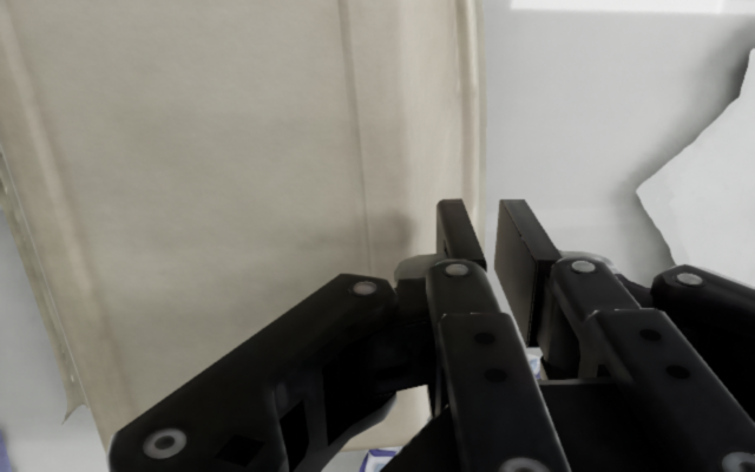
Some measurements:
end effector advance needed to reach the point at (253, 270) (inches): 0.5
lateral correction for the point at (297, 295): left
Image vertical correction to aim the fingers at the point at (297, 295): down
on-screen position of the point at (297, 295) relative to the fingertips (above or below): below
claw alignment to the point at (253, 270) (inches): left: 2.4; down: 0.6
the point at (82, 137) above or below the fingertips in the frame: above
